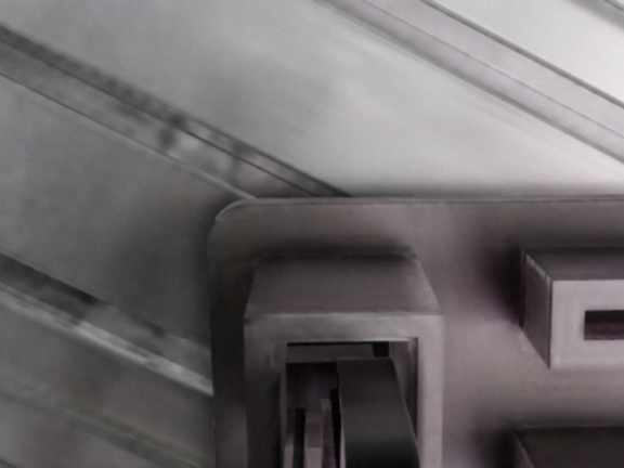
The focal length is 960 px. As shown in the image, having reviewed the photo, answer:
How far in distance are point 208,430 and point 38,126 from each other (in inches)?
2.72

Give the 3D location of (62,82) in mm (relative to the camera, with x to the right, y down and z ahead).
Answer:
(-50, -30, 194)

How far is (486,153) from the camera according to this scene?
18.4 cm

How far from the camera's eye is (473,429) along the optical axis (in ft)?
0.62

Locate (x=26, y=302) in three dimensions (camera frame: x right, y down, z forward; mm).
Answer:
(-59, 14, 202)

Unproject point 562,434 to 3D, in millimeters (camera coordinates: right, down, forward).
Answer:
(49, 39, 184)

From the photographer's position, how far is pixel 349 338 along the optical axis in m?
0.14

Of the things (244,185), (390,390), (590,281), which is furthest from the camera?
(244,185)

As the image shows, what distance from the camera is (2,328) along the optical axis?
0.628 feet

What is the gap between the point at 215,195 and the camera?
0.19 metres

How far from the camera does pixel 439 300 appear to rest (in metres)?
0.18

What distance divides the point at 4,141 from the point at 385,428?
0.10 metres

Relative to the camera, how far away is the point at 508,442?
0.19 m

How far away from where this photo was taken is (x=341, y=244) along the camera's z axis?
0.18 m

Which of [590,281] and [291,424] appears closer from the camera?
[590,281]

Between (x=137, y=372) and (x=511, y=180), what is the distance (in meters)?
0.08

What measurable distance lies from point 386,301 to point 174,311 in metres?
0.06

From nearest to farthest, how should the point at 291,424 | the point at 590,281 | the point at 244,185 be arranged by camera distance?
the point at 590,281
the point at 291,424
the point at 244,185

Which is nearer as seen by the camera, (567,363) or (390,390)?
(390,390)

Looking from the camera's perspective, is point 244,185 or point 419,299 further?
point 244,185

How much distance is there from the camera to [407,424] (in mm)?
120

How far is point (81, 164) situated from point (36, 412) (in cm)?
5.2

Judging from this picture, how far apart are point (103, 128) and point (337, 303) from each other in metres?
0.06
